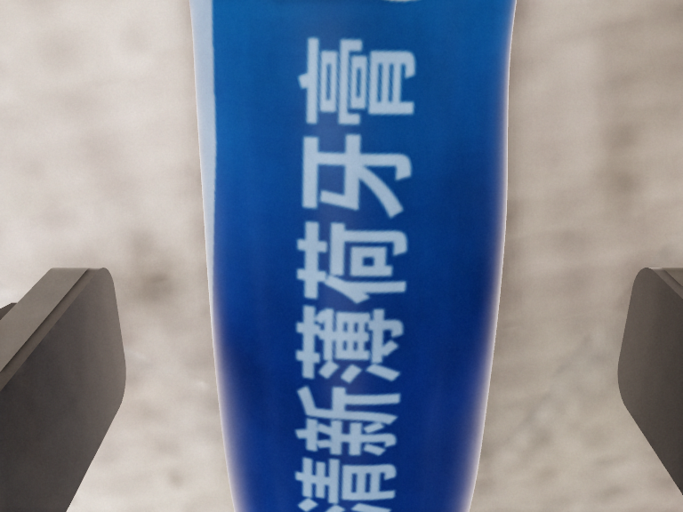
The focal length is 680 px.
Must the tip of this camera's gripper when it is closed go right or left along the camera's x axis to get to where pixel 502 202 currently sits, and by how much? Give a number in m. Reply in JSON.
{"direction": "right", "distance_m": 0.017}

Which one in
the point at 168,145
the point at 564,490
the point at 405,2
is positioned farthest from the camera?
the point at 564,490

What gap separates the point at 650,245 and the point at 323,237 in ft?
0.20

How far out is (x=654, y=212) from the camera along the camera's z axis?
0.11 metres

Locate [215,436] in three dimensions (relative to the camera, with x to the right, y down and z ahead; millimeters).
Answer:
(-24, 34, 129)

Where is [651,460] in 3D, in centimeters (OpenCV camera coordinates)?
(6.1, 4.0, 13.2)

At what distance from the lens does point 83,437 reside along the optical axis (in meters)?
0.09

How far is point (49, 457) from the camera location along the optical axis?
75mm

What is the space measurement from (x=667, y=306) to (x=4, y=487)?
79mm

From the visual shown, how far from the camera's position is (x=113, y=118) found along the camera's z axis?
10.5 centimetres

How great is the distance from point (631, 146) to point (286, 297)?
61 mm

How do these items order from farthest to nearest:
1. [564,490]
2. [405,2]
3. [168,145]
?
1. [564,490]
2. [168,145]
3. [405,2]

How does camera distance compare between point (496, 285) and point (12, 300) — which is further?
point (12, 300)

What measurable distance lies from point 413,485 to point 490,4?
64mm

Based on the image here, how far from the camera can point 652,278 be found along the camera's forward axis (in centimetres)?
9.0

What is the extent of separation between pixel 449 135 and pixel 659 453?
5.0 cm

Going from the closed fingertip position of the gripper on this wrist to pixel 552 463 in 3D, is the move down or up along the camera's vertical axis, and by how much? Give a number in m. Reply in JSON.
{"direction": "down", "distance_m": 0.031}

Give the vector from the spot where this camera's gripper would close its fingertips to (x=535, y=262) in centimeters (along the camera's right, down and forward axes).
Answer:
(2.8, -0.8, 1.5)

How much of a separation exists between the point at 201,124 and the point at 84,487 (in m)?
0.09

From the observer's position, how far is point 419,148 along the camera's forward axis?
82mm

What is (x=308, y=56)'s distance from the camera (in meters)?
0.08

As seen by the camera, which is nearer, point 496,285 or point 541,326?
point 496,285

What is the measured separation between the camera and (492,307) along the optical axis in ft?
0.31

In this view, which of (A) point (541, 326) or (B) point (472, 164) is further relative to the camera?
(A) point (541, 326)

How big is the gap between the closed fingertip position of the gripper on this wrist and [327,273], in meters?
0.02

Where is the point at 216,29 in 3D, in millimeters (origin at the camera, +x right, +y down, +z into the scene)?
(-15, -28, 83)

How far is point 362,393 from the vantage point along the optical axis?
8.8cm
